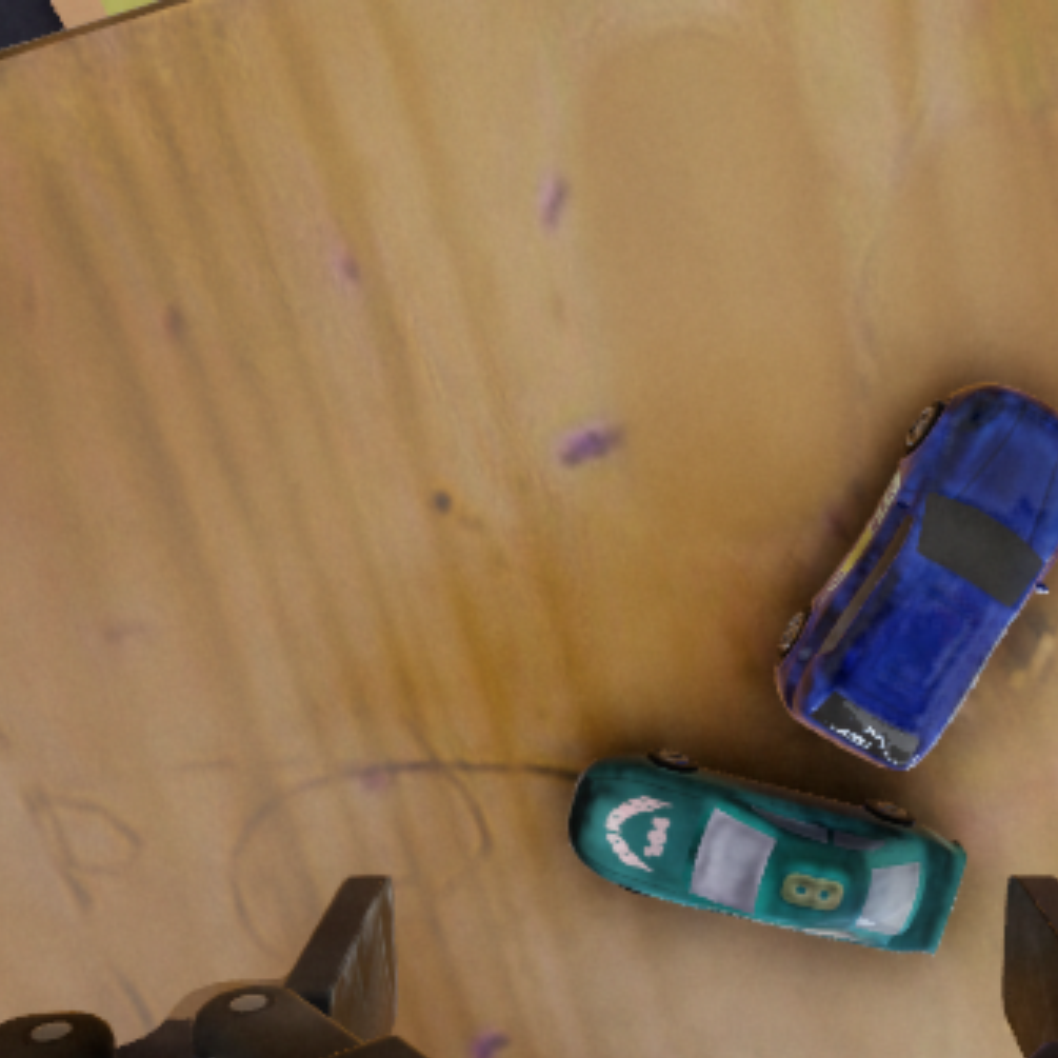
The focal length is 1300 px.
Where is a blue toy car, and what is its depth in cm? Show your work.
Position in the image: (926, 551)
Opposite edges: (834, 741), (1045, 404)
Size in pixels = √((1045 - 834)² + (741 - 404)²) = 398 px
Actual size ≈ 6.6 cm
Distance = focal length · actual size / size in pixels = 1300 · 6.6 / 398 = 21.6 cm
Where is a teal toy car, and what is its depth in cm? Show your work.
Position in the image: (630, 829)
Opposite edges: (571, 802), (956, 895)
Size in pixels = √((956 - 571)² + (895 - 802)²) = 396 px
Actual size ≈ 7.1 cm
Distance = focal length · actual size / size in pixels = 1300 · 7.1 / 396 = 23.3 cm
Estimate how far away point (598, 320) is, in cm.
22.3
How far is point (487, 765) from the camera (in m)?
0.238
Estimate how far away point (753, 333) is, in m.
0.224
